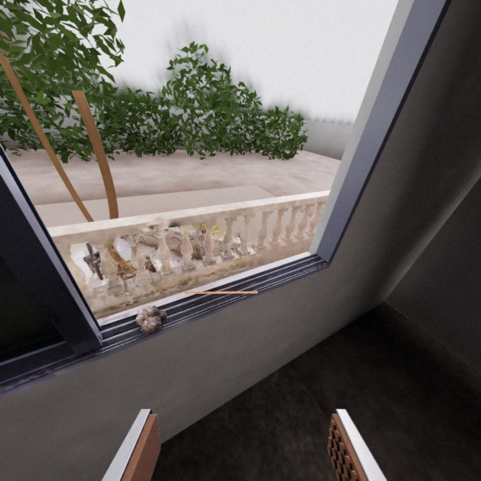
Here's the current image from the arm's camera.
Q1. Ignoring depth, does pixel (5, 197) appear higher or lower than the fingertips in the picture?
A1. higher

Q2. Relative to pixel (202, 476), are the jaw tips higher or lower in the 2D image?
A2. higher

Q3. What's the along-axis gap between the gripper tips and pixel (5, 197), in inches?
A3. 8.3 inches

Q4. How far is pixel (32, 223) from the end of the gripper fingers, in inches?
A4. 16.8 inches

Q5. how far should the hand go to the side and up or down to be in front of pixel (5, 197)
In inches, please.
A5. 13.6 inches left, 4.1 inches up

